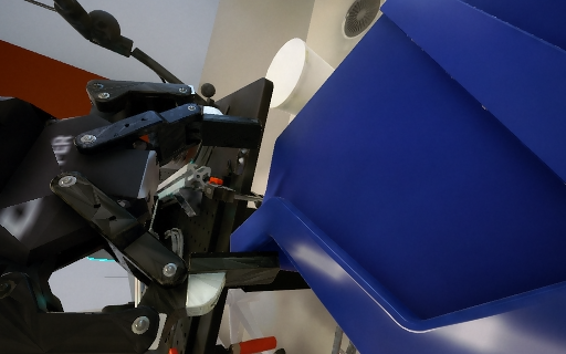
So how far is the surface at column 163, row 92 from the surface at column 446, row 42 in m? The distance separating the surface at column 163, row 92 and the surface at column 446, row 42 is roughly 0.152 meters.
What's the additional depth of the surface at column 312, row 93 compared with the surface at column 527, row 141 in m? Behind the surface at column 527, row 141, at a greater camera distance, sits the surface at column 312, row 93, by 1.116 meters.
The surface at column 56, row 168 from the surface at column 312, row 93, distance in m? The segment joining the surface at column 56, row 168 and the surface at column 312, row 93 has a length of 1.139 meters.
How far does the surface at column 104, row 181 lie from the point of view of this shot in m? Measured from the camera, the surface at column 104, row 181 is 0.116 meters away.
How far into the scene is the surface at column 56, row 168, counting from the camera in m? In this image, the depth of the surface at column 56, row 168 is roughly 0.114 meters.
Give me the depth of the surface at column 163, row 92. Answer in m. The distance between the lens and the surface at column 163, row 92 is 0.162 meters.
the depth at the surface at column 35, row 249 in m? The estimated depth of the surface at column 35, row 249 from the camera is 0.093 meters.
